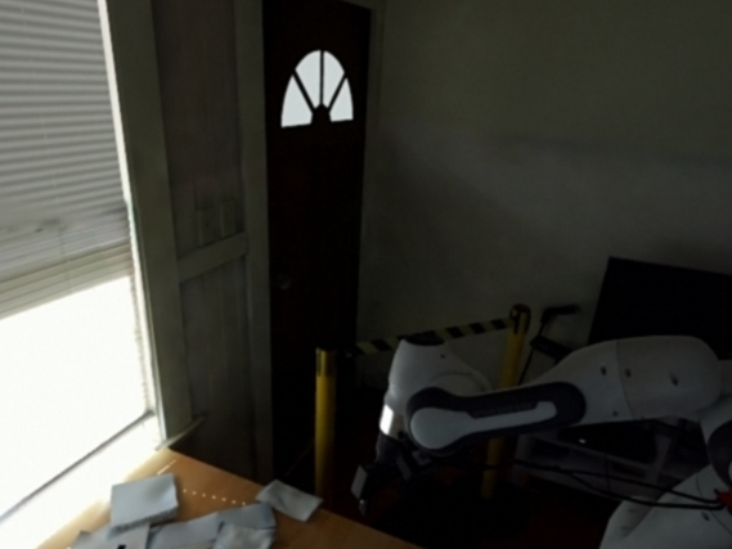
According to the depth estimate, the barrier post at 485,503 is 7 ft from the camera.
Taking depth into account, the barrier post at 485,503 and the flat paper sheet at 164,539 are 5 ft apart.
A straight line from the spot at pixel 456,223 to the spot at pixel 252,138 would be 4 ft long.
